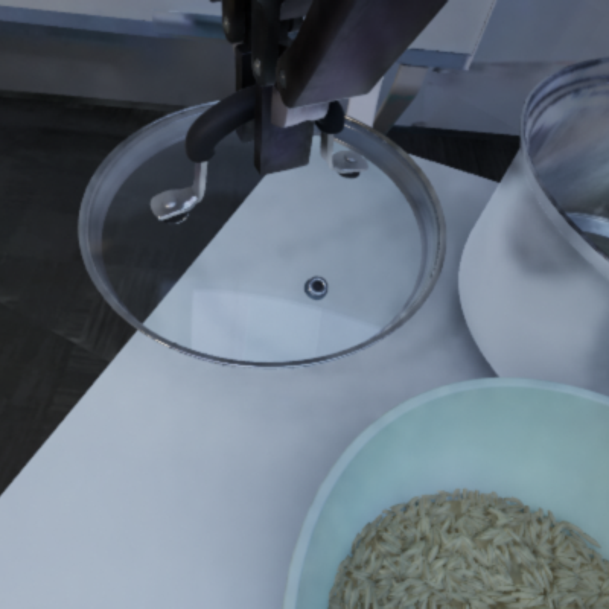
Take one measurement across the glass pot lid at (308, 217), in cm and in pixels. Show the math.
Actual size ≈ 16.2 cm
Edges: (97, 290), (427, 177)
Size in pixels = √((427 - 97)² + (290 - 177)²) = 349 px
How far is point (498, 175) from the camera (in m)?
1.301
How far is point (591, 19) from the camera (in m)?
1.148
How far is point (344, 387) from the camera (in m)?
0.228
